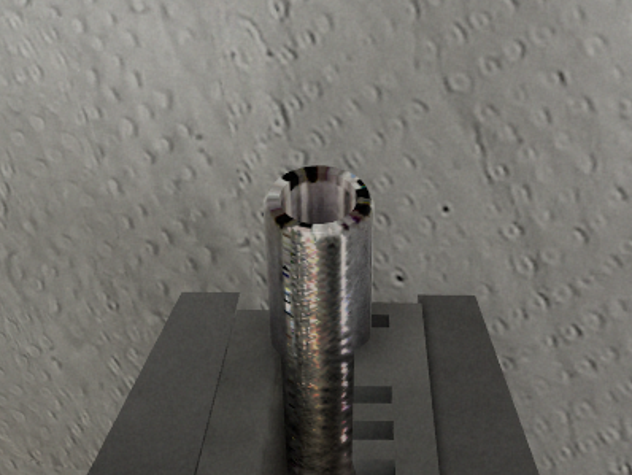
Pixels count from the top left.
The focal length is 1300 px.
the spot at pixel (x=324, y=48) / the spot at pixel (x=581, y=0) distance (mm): 24
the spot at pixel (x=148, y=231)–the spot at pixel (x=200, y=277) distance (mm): 7
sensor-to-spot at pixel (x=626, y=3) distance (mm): 102
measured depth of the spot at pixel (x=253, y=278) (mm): 130
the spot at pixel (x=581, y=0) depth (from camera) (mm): 103
